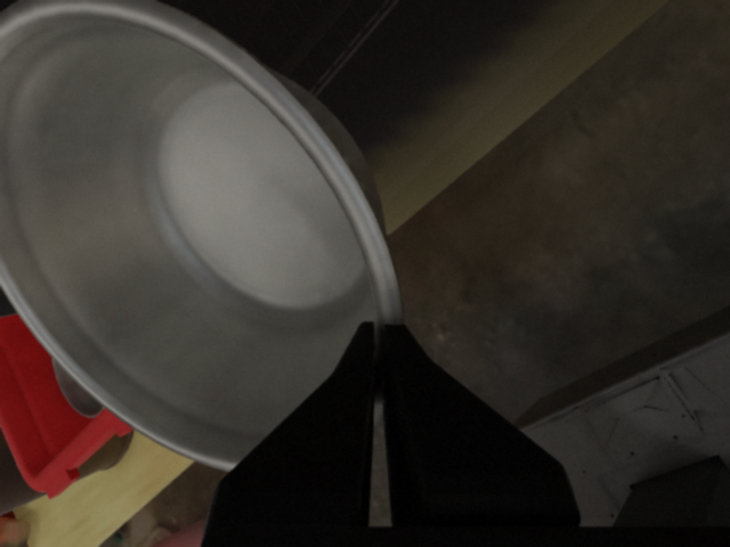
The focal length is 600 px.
### Does the camera see the point at <521, 481> from a shorter distance than the point at <210, 71>?
Yes.

### Which is farther from the spot the photo was taken from, the point at <143, 153> or the point at <622, 463>?
The point at <622, 463>.

### Between the point at <30, 311> and the point at <210, 71>, how far is it?
~102 mm.

### Taking depth into account, what's the distance between the point at <143, 153> and the point at <152, 234>?
~31 mm.

### Please report the distance between the lens and the point at <492, 532>.
~75 mm.

